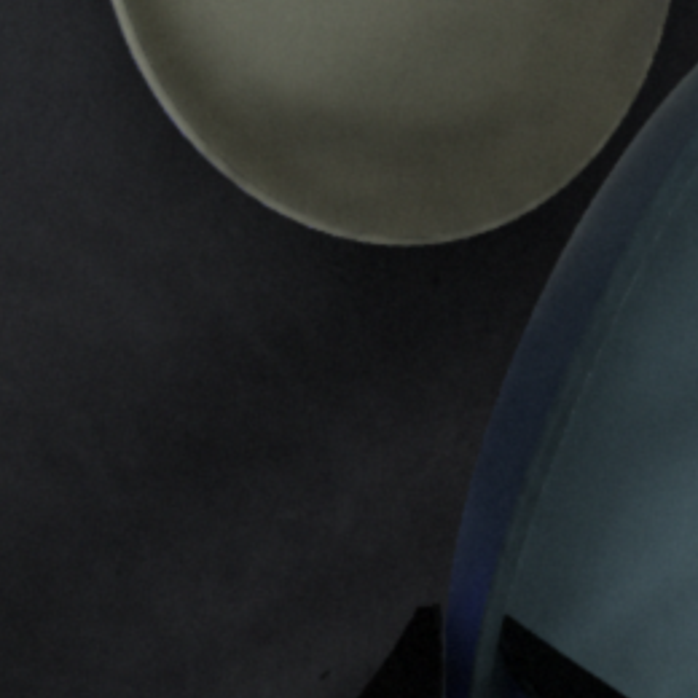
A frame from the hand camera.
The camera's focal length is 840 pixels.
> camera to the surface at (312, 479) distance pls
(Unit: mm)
309 millimetres
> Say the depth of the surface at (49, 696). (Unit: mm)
284 millimetres
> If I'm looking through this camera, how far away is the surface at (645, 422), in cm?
13.2 centimetres
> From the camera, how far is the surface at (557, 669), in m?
0.090 metres
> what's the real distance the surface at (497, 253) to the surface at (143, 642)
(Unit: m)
0.198 metres
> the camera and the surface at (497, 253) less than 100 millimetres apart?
Nope
